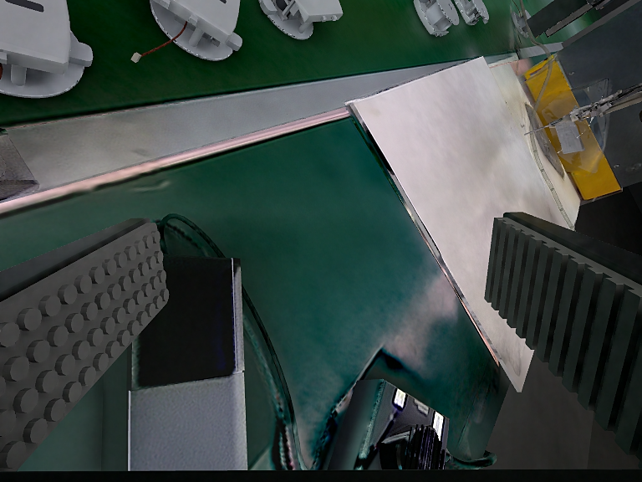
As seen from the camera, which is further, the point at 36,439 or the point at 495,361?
the point at 495,361

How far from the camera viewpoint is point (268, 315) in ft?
0.818

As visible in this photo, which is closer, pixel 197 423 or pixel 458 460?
pixel 197 423

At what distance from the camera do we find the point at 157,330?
159mm

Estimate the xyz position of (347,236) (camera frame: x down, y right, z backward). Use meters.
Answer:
(-0.004, 0.023, -0.324)

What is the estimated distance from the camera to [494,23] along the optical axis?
89.0cm

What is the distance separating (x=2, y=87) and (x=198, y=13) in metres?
0.126

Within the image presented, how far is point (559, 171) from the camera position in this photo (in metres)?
0.829

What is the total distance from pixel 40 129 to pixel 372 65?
358 mm

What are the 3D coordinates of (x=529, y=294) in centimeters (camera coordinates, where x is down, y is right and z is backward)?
(1.1, 4.2, -7.5)

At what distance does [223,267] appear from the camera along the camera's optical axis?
18.8cm

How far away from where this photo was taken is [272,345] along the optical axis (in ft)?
0.783

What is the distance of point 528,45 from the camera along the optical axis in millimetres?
1067

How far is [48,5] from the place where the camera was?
0.612ft

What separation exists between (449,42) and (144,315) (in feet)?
2.352

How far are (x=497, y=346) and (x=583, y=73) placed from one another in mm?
704

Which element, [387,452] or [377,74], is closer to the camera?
[387,452]
